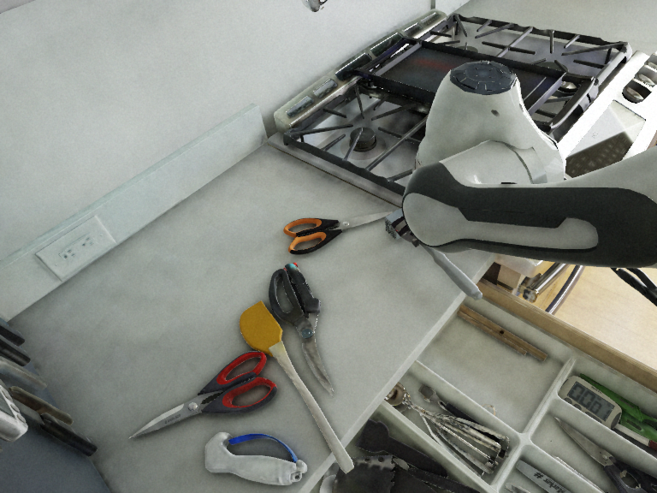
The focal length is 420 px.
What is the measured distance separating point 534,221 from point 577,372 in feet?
1.823

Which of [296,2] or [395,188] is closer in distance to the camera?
[395,188]

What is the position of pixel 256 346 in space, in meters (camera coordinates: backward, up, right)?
(-0.673, -0.159, -0.116)

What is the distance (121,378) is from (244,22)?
745 mm

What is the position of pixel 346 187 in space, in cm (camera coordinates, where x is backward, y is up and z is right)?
(-91.8, 12.8, 4.0)

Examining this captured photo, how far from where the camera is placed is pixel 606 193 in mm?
284

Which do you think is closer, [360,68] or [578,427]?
[578,427]

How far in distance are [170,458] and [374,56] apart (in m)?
1.067

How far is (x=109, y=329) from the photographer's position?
29.51 inches

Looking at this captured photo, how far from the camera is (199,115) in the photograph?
0.924 meters

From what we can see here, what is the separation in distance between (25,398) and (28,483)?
0.142 meters

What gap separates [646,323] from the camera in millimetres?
1566

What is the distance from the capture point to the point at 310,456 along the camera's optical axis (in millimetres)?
566

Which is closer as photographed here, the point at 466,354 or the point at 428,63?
the point at 466,354

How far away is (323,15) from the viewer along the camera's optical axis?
1.056 meters

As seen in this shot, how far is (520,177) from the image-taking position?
0.429 meters

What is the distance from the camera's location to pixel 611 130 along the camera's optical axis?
3.000 feet
